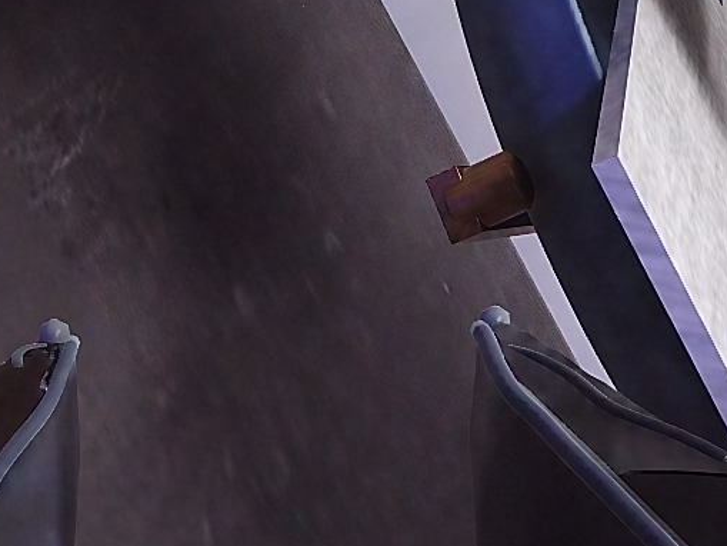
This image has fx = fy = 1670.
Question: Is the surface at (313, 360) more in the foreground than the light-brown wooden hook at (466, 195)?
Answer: no

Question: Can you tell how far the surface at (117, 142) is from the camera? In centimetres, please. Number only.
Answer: 43.1

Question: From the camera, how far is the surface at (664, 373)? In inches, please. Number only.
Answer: 11.1

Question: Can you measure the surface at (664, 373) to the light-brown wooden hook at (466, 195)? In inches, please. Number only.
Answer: 1.8

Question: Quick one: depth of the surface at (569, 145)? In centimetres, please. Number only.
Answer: 27.6

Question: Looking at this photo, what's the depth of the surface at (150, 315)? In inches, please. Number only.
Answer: 16.1

